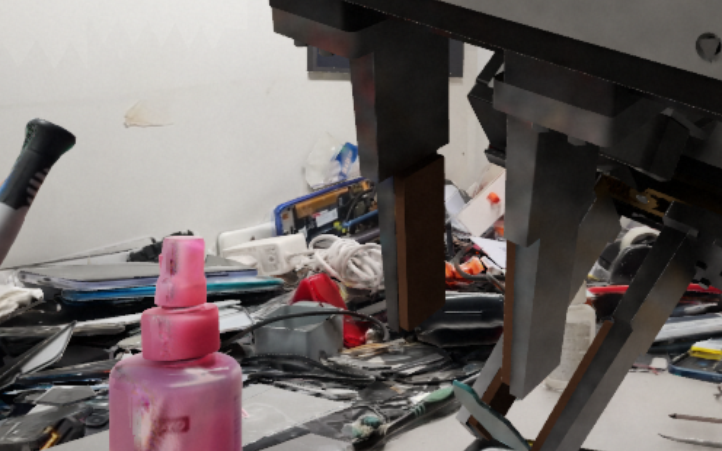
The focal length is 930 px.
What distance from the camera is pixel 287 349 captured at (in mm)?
675

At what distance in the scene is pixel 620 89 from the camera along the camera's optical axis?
0.152 metres

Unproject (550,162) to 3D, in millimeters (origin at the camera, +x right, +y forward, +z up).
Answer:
(38, 183, 13)

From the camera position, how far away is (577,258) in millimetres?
291

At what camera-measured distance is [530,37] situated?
155 mm

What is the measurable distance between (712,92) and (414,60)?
86mm

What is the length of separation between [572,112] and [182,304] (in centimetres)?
22.3

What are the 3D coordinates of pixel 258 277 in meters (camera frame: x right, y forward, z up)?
(-0.081, 0.770, -0.041)

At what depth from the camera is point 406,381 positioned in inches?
25.45

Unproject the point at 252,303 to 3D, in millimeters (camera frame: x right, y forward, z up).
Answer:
(-84, 758, -61)

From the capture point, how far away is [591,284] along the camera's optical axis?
0.809m

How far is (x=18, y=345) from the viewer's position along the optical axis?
0.625 meters

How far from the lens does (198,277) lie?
1.171 ft

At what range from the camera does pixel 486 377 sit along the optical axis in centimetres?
27.7
